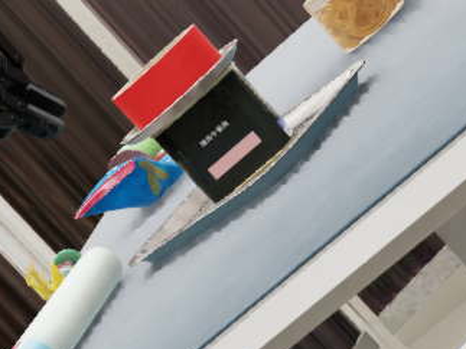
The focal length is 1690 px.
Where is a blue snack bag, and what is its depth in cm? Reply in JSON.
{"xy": [139, 188], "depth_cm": 194.9}
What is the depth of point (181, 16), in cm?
294.5
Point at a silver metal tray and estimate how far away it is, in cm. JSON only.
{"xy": [160, 245], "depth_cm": 150.5}
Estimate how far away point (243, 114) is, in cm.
149.9
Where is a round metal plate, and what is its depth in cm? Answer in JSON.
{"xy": [140, 136], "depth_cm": 147.9}
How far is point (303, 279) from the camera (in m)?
1.088
